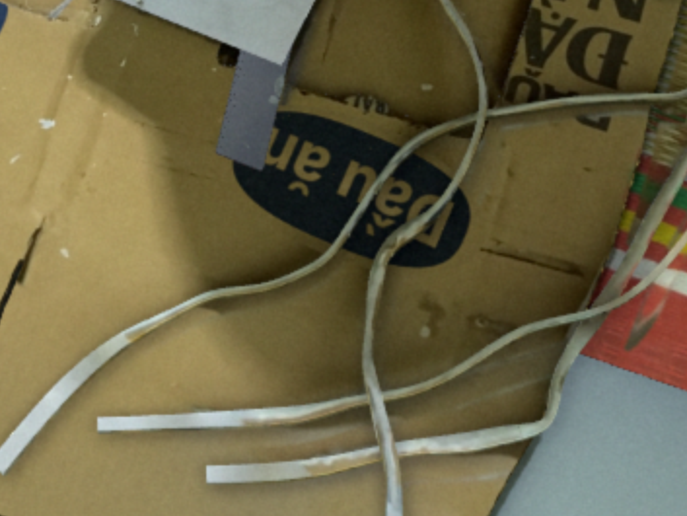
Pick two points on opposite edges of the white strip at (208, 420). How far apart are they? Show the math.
True size ≈ 14.1 cm
Edges: (97, 430), (356, 407)
Apparent size = √((356 − 97)² + (430 − 407)²) = 260 px
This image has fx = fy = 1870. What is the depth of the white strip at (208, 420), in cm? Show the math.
Depth = focal length × true size ÷ apparent size = 1870 × 14.1 ÷ 260 = 101.4 cm
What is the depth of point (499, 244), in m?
1.049
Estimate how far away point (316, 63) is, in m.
1.089
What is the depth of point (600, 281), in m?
1.050
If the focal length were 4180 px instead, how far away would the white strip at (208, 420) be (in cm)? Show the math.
Depth = focal length × true size ÷ apparent size = 4180 × 14.1 ÷ 260 = 226.7 cm
